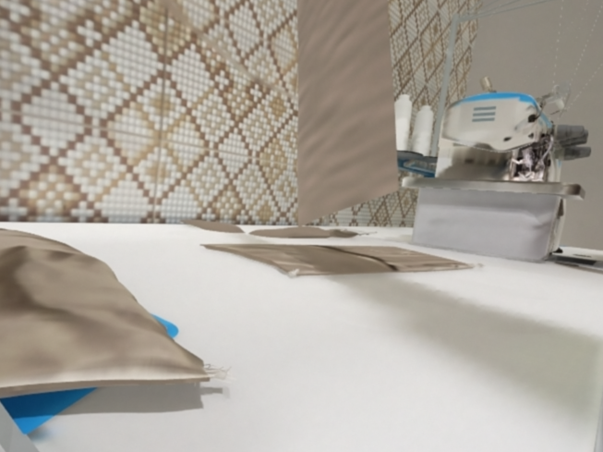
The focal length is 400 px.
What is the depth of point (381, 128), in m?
0.235
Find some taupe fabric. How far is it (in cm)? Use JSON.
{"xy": [304, 232], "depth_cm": 57.3}
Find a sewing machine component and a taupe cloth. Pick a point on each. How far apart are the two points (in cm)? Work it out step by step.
Sewing machine component: pixel (519, 206), depth ≈ 53.7 cm
Taupe cloth: pixel (42, 320), depth ≈ 12.5 cm
Gap across the image ≈ 43.9 cm
Depth gap = 53.7 - 12.5 = 41.2 cm
Total distance = √(gap across the image² + depth gap²) = √(43.9² + 41.2²) = 60.2 cm
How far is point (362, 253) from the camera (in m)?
0.395
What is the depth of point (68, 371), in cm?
9.4
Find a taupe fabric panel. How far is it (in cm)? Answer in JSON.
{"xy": [390, 262], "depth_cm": 35.5}
